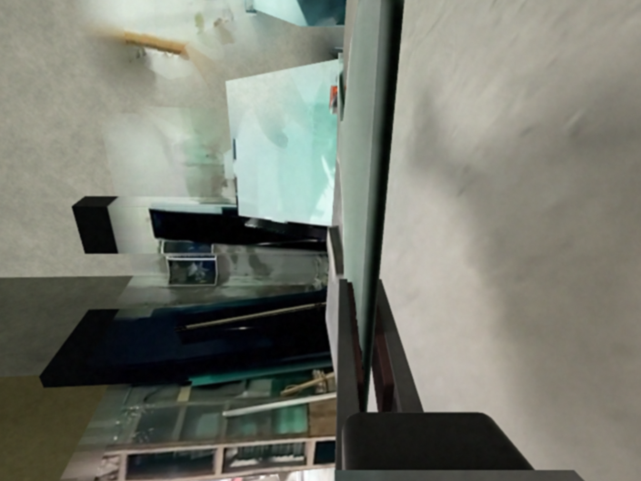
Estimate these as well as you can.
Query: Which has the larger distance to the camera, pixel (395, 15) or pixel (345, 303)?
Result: Pixel (345, 303).
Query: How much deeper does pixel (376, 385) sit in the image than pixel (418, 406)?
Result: ~2.4 centimeters.
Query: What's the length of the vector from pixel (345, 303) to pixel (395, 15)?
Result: ~9.6 centimeters.
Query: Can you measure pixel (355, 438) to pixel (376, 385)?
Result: ~7.7 centimeters.
